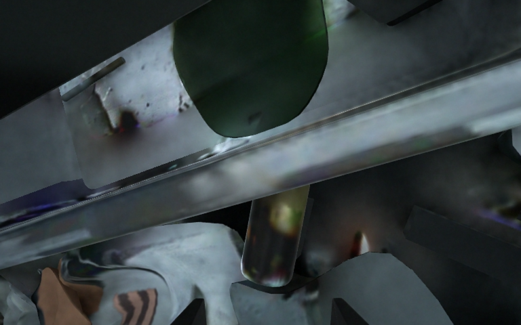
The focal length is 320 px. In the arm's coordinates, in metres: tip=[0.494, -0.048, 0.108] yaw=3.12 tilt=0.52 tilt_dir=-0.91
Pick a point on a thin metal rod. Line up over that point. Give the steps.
Thin metal rod: at (116, 65)
Going straight down, the gripper lands at: (319, 249)
Gap right in the image ≈ -0.150 m
Gap up in the image ≈ 0.129 m
Image right, in the arm's axes = (cos(yaw), sin(yaw)) = (cos(3.12), sin(3.12)) = (-1.000, 0.022)
Image up, in the arm's axes = (-sin(yaw), cos(yaw)) = (-0.022, -1.000)
Move = gap right × image right + gap up × image up = -0.150 × (-1.000, 0.022) + 0.129 × (-0.022, -1.000) = (0.147, -0.132) m
Goal = tip + move = (0.494, -0.048) + (0.147, -0.132) = (0.641, -0.180) m
Length of the move = √(0.147² + (-0.132)²) = 0.198 m
Lined up before moving (within 0.02 m)? 0.198 ≥ 0.02, so no
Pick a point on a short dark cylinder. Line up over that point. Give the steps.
Short dark cylinder: at (280, 214)
Going straight down, the gripper lands at: (319, 249)
Gap right in the image ≈ -0.003 m
Gap up in the image ≈ 0.029 m
Image right, in the arm's axes = (cos(yaw), sin(yaw)) = (cos(3.12), sin(3.12)) = (-1.000, 0.022)
Image up, in the arm's axes = (-sin(yaw), cos(yaw)) = (-0.022, -1.000)
Move = gap right × image right + gap up × image up = -0.003 × (-1.000, 0.022) + 0.029 × (-0.022, -1.000) = (0.002, -0.029) m
Goal = tip + move = (0.494, -0.048) + (0.002, -0.029) = (0.496, -0.077) m
Length of the move = √(0.002² + (-0.029)²) = 0.029 m
Lined up before moving (within 0.02 m)? 0.029 ≥ 0.02, so no
